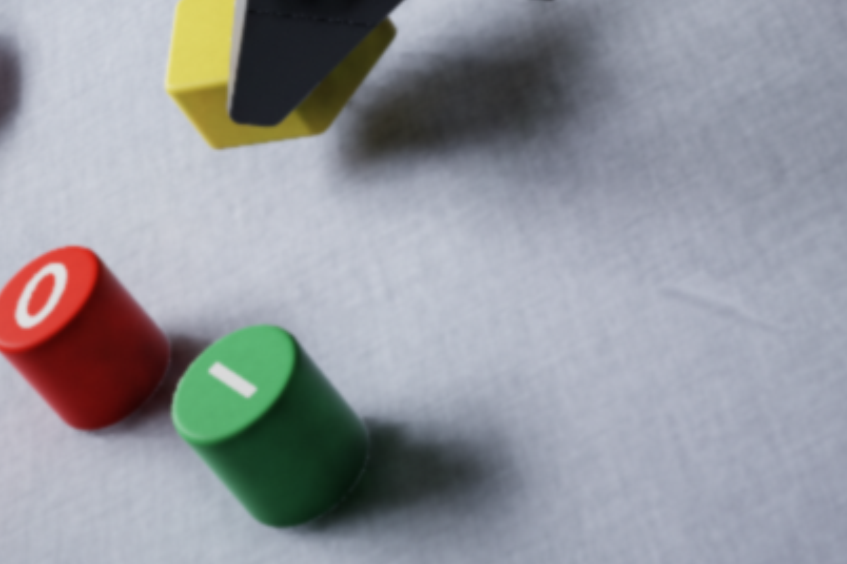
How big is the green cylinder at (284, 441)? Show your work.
Real size ≈ 3.9 cm
Opposite edges: (205, 349), (337, 502)
Size in pixels = √((337 − 205)² + (502 − 349)²) = 202 px
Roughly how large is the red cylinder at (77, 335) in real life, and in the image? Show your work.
Real size ≈ 3.9 cm
Opposite edges: (19, 270), (141, 406)
Size in pixels = √((141 − 19)² + (406 − 270)²) = 183 px
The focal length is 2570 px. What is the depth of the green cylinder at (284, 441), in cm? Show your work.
Depth = focal length × real size ÷ size in pixels = 2570 × 3.9 ÷ 202 = 49.6 cm
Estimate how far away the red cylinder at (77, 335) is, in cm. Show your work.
Depth = focal length × real size ÷ size in pixels = 2570 × 3.9 ÷ 183 = 54.8 cm
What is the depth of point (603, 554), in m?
0.455
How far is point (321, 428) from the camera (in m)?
0.488
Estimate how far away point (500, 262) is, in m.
0.524
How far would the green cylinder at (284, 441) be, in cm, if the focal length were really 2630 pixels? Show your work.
Depth = focal length × real size ÷ size in pixels = 2630 × 3.9 ÷ 202 = 50.8 cm
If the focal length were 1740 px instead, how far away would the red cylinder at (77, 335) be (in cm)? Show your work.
Depth = focal length × real size ÷ size in pixels = 1740 × 3.9 ÷ 183 = 37.1 cm
